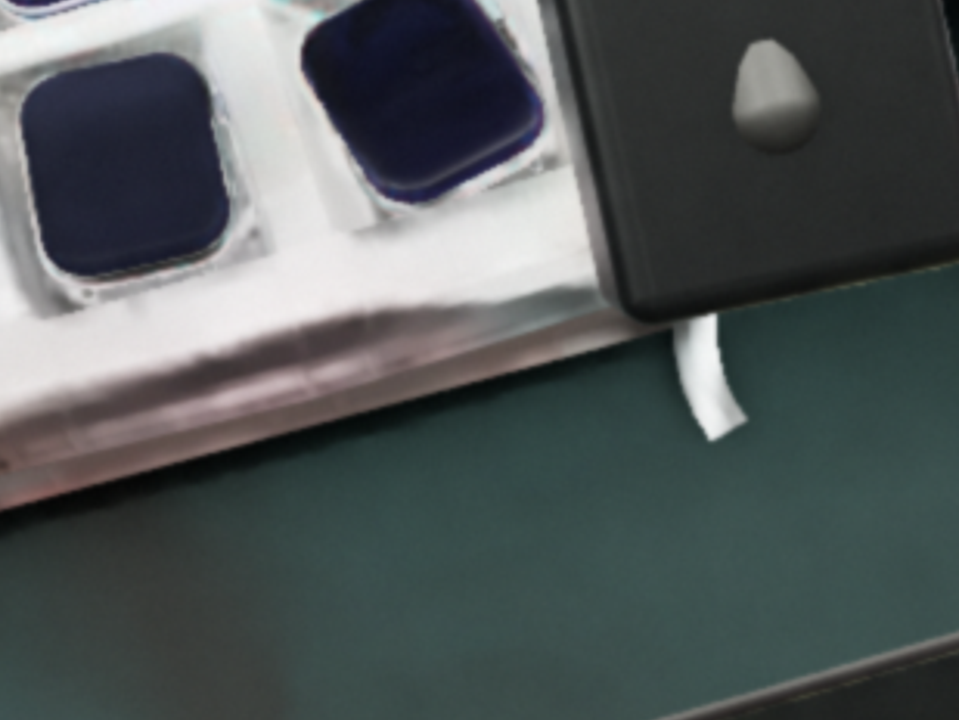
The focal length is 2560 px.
the dark watch at column 125, row 131 width across ... 3.8 centimeters.
the dark watch at column 125, row 131 distance from lens ... 48.2 centimeters.
